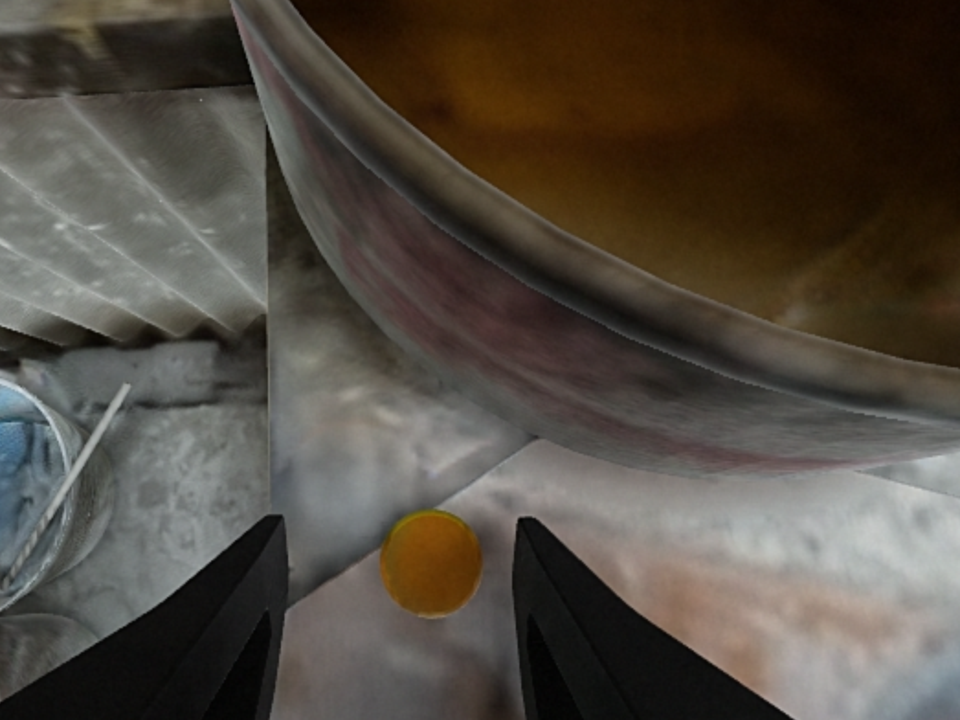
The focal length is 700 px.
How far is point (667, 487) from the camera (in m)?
0.125
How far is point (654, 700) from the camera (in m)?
0.060
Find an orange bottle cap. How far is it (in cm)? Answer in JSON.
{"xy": [450, 570], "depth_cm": 11.9}
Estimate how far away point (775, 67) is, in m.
0.135
